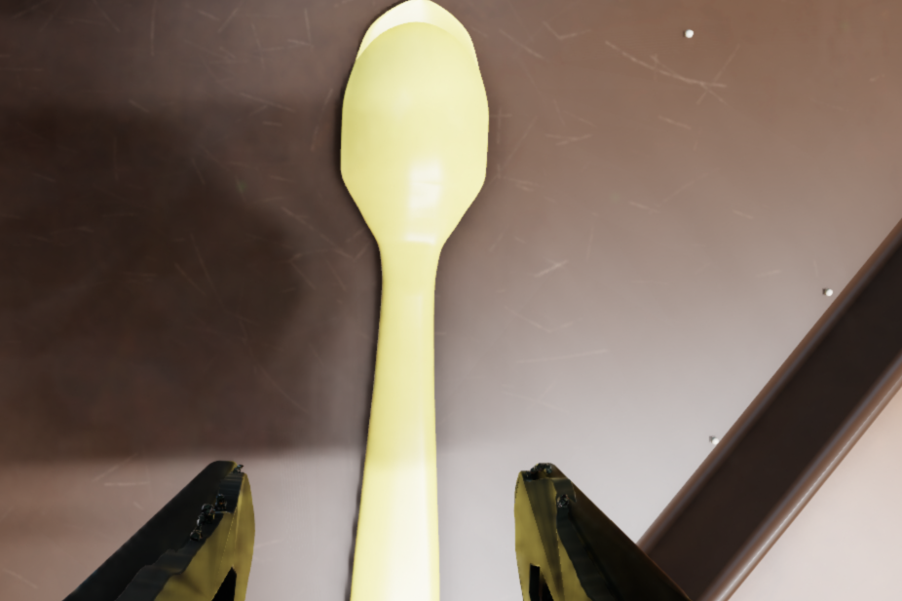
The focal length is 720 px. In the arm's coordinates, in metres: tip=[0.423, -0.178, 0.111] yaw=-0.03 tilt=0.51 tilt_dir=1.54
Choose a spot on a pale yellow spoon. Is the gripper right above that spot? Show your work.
Pale yellow spoon: pixel (428, 186)
Going straight down, the gripper lands at: (394, 411)
Offset right in the picture ≈ 0.007 m
Offset up in the picture ≈ 0.049 m
Picture right, in the arm's axes = (cos(yaw), sin(yaw)) = (cos(-0.03), sin(-0.03)) = (1.000, -0.030)
Picture up, in the arm's axes = (-sin(yaw), cos(yaw)) = (0.030, 1.000)
Move = offset right × picture right + offset up × picture up = 0.007 × (1.000, -0.030) + 0.049 × (0.030, 1.000) = (0.008, 0.049) m
Target = tip + move = (0.423, -0.178) + (0.008, 0.049) = (0.431, -0.129) m
Distance to move = √(0.008² + 0.049²) = 0.050 m
Lined up (within 0.02 m)? 0.050 ≥ 0.02, so no
